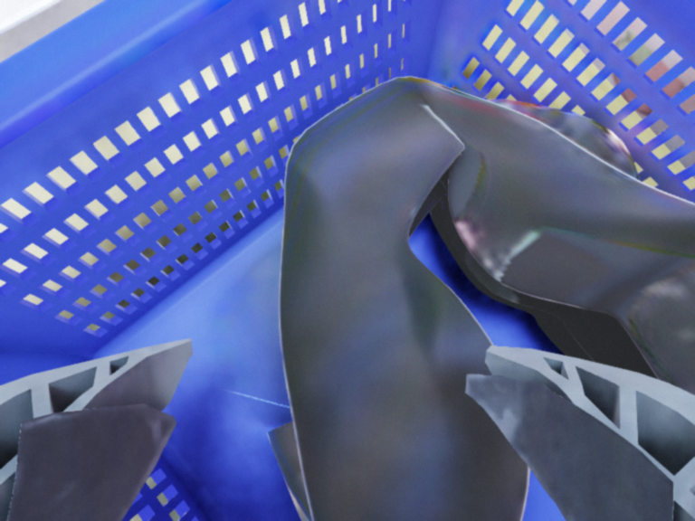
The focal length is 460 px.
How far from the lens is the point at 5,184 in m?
0.120

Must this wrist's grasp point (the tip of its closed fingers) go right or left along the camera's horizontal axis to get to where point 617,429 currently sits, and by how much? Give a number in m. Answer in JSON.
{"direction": "right", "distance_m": 0.046}

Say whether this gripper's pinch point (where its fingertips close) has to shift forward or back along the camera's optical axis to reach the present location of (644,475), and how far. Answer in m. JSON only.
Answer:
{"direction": "back", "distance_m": 0.060}

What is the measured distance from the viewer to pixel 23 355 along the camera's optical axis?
0.163 meters

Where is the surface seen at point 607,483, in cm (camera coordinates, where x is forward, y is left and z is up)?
(6.9, -3.9, -3.3)

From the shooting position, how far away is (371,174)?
15.8cm

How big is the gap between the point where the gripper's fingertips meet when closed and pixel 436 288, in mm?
60

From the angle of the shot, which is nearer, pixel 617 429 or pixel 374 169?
pixel 617 429

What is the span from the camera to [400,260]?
0.539ft

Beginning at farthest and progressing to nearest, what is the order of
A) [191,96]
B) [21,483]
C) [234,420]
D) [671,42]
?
[191,96]
[234,420]
[671,42]
[21,483]

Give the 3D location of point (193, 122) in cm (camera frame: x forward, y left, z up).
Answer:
(14.4, 4.8, 4.3)

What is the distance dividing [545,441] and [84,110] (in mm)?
133

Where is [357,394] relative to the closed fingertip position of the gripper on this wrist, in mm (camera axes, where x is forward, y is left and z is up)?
(49, -7, -20)

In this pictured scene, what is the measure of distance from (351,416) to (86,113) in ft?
0.420

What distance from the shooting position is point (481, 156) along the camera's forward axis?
170mm

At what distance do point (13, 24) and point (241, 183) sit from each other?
3.95 inches

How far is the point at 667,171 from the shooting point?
0.544 feet

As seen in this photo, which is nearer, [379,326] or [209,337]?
[379,326]

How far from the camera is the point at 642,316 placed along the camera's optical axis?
139 millimetres

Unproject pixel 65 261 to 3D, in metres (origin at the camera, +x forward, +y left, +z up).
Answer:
(0.149, 0.091, 0.000)

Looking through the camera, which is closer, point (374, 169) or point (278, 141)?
point (374, 169)

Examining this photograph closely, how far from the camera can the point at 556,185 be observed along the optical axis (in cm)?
16.6

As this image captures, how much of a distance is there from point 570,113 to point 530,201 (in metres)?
0.040

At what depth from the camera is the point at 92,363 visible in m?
0.099

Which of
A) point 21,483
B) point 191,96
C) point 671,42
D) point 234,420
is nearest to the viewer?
point 21,483
